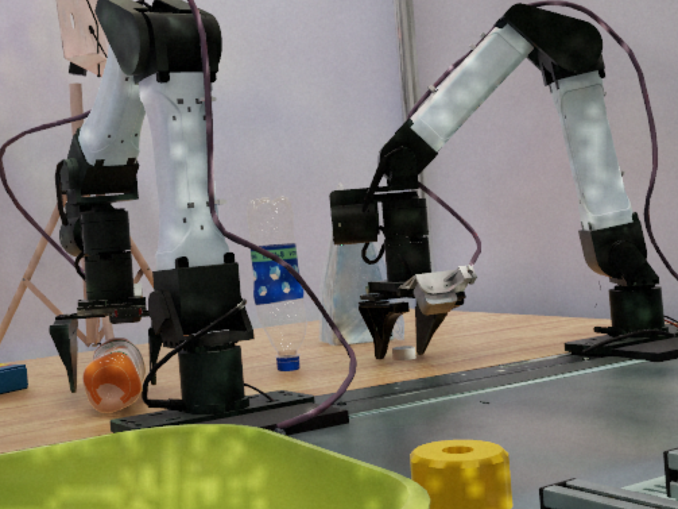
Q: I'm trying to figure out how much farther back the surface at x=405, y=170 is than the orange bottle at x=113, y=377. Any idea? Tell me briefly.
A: Around 0.19 m deeper.
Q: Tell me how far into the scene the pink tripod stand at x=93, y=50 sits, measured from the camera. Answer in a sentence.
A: The depth is 1.51 m.
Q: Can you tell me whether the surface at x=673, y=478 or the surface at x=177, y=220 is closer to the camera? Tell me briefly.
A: Looks like the surface at x=673, y=478.
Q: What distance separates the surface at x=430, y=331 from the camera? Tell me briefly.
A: Somewhere near 1.40 m.
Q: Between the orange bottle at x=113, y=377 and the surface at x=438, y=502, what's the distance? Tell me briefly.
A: Best guess: 0.68 m.
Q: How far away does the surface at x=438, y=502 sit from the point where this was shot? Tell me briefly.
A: Looks like 0.52 m.
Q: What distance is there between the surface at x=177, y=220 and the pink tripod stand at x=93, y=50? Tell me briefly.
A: Around 0.59 m.
